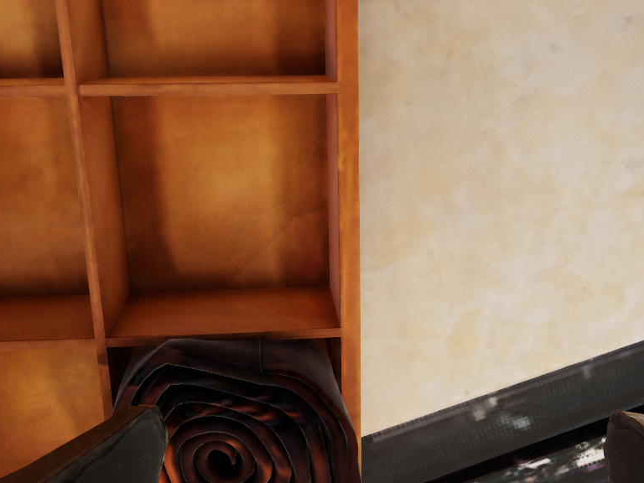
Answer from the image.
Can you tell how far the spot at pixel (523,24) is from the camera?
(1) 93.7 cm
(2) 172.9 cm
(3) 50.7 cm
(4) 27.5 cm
4

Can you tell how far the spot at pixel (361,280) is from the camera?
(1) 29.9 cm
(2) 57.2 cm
1

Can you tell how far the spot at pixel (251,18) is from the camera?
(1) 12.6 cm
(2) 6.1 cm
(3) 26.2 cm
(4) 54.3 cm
3

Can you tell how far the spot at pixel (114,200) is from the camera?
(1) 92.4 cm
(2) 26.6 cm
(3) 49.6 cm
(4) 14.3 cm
2

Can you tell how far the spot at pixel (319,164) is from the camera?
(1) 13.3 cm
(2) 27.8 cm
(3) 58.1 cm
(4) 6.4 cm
2

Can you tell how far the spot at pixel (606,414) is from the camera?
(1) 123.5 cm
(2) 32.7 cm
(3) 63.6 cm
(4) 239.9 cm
2

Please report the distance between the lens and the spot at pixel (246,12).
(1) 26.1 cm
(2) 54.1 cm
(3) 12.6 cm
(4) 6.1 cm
1

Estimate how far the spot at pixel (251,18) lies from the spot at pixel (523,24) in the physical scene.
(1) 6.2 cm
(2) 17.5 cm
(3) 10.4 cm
3

